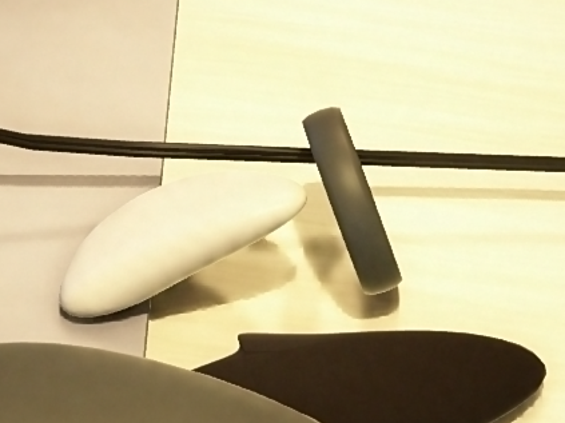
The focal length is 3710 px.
Input: What's the distance to the spot at [206, 226] from the camera position? Report lengths in meters. Roughly is fine.
Output: Around 1.5m.
Input: distance from camera to the spot at [550, 284]? Report lengths in meters. Roughly is fine.
Output: Around 1.6m.
Input: Camera-to-spot at [520, 91] range? Report lengths in meters. Roughly is fine.
Output: Around 1.7m.
Input: Is the spot at [111, 296] in excess of 3m from the lens? Write 1 for yes and 0 for no.
Output: 0
Input: How far back from the lens is the spot at [265, 82]? Report lengths in meters. Roughly is fine.
Output: Around 1.7m.
Input: the depth at the spot at [380, 27]? Report lengths in meters. Roughly is fine.
Output: Around 1.7m.
